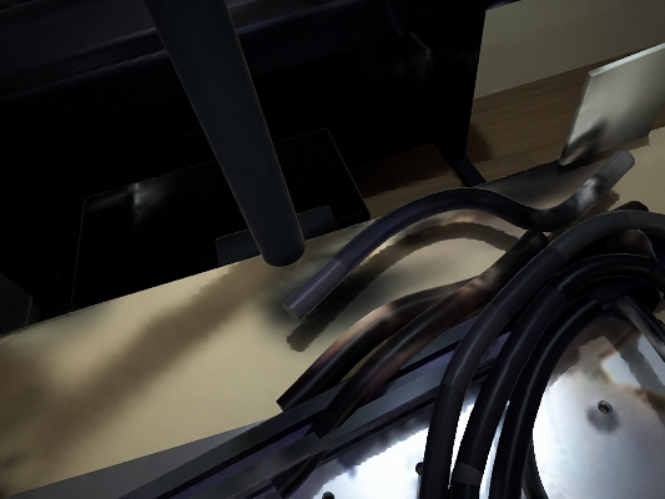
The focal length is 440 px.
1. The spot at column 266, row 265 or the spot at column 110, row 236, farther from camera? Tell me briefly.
I'd go with the spot at column 110, row 236.
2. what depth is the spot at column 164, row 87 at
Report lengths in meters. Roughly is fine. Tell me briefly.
0.86 m.
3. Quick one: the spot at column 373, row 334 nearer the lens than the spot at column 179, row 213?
yep
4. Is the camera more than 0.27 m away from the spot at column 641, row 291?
nope
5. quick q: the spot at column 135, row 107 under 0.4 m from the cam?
nope
